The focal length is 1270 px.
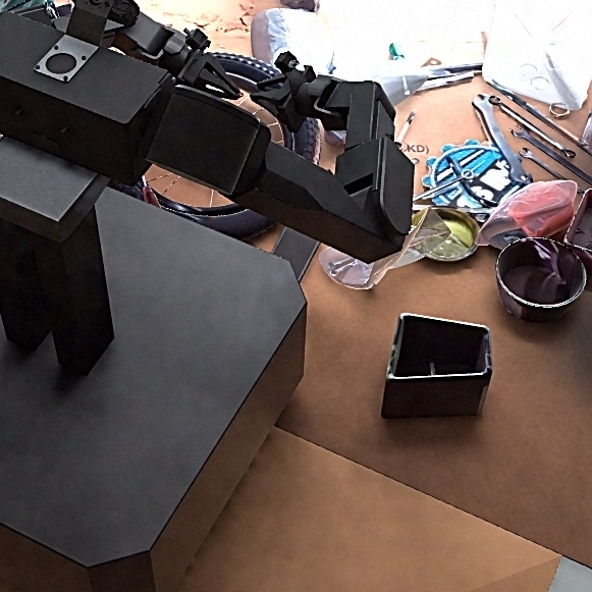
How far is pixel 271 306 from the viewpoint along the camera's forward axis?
1.992 metres

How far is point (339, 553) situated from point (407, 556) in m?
0.106

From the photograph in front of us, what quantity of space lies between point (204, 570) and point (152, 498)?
0.858 ft

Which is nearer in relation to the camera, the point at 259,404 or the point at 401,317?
the point at 259,404

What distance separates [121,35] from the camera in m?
2.165

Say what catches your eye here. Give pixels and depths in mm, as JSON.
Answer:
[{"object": "dark open box", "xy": [402, 397], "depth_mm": 2118}, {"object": "translucent plastic bag", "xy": [559, 67], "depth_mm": 2605}]

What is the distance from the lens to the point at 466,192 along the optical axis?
8.129ft

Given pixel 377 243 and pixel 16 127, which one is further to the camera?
pixel 377 243

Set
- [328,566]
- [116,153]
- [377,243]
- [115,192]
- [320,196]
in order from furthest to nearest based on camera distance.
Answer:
[115,192] → [328,566] → [377,243] → [320,196] → [116,153]

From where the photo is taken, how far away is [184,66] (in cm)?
216.6

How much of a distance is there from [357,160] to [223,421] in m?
0.441

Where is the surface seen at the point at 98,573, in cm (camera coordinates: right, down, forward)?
(-27.0, 37.9, 173.6)

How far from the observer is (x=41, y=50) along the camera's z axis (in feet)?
5.380

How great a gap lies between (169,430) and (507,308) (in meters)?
0.748

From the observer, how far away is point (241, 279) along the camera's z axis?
6.636ft

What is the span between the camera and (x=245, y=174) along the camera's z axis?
1642 mm

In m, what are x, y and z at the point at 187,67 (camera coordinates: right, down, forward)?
(-0.185, -0.391, 2.165)

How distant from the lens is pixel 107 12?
1633mm
